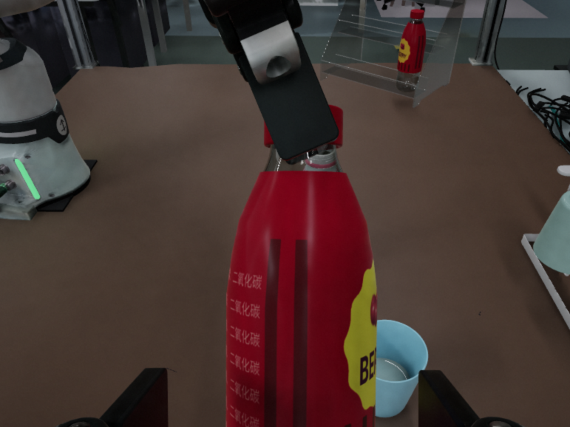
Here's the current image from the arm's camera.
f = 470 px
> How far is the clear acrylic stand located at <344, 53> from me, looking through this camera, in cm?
Somewhere near 129.2 cm.
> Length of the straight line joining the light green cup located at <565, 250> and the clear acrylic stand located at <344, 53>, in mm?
Approximately 904 mm.
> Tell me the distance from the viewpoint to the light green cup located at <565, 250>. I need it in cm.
55.1 cm from the camera.
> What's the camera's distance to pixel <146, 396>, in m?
About 0.128 m from the camera.
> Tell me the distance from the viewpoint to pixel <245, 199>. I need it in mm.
Depth: 828 mm.
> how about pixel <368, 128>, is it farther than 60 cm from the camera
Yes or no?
Yes
